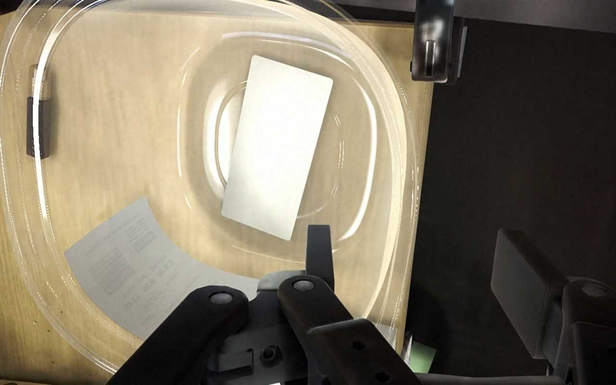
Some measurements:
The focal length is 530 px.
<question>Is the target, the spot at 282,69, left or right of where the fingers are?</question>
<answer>left</answer>
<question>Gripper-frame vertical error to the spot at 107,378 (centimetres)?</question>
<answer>20.2 down</answer>
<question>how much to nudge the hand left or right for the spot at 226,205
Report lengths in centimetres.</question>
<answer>8.6 to the left</answer>
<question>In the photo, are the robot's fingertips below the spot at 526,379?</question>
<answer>no</answer>
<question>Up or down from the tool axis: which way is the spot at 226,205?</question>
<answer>down</answer>
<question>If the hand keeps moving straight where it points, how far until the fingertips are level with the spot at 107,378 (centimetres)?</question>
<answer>18.6</answer>
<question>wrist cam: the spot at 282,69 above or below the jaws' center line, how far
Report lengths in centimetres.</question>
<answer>4.3 up</answer>
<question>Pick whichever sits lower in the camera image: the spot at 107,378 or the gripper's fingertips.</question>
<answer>the spot at 107,378</answer>
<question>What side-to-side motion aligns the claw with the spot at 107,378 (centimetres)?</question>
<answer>19.6 to the left</answer>
